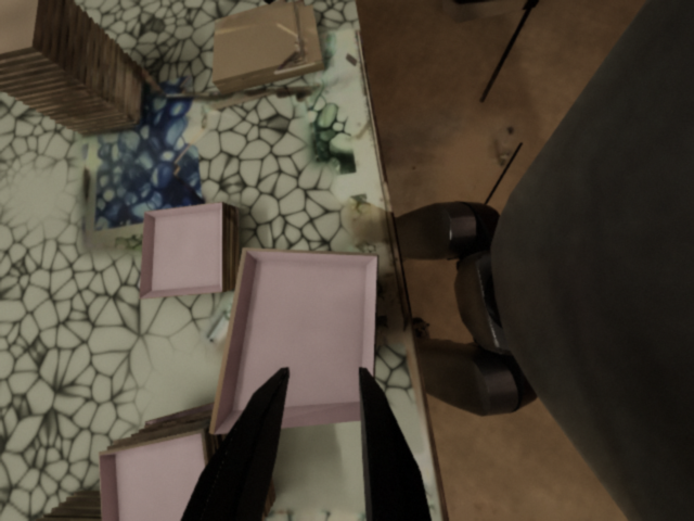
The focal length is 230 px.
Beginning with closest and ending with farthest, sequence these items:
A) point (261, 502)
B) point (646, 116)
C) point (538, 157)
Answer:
point (646, 116) → point (261, 502) → point (538, 157)

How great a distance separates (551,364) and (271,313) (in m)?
0.160

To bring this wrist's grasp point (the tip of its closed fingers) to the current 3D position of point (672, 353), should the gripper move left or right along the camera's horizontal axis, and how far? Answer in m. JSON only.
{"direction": "right", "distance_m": 0.077}

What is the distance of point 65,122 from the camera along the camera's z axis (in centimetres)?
32.8

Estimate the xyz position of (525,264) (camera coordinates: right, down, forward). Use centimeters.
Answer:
(9.4, 0.2, 12.1)

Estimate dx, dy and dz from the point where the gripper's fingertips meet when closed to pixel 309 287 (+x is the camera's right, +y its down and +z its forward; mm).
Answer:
(-16, -33, 58)

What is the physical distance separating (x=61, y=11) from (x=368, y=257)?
461 millimetres

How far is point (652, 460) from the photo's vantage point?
5.5cm

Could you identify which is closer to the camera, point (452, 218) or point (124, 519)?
point (124, 519)

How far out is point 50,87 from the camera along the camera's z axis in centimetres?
28.0

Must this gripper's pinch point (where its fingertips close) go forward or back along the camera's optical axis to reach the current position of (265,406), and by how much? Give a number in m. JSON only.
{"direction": "back", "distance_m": 0.027}

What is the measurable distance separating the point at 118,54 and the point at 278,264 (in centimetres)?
43.0

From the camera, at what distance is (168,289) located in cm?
27.2

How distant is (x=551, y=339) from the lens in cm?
10.1

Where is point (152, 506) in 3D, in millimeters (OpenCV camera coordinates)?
(-164, 207, 195)

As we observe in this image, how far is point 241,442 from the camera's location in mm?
71

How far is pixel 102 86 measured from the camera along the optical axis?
0.302m

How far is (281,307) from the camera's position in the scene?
0.165 metres

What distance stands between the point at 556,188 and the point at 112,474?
371 mm

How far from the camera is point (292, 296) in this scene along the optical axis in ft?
0.545

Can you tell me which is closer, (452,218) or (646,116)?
(646,116)

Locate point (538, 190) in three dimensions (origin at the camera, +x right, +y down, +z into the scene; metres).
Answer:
(0.087, -0.032, 0.105)

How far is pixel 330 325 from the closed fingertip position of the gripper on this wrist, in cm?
5.1

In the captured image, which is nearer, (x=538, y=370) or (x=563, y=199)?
(x=563, y=199)

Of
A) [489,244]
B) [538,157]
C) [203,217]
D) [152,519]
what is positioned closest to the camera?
[538,157]

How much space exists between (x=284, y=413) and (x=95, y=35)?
508 mm

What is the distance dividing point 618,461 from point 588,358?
3.0 centimetres
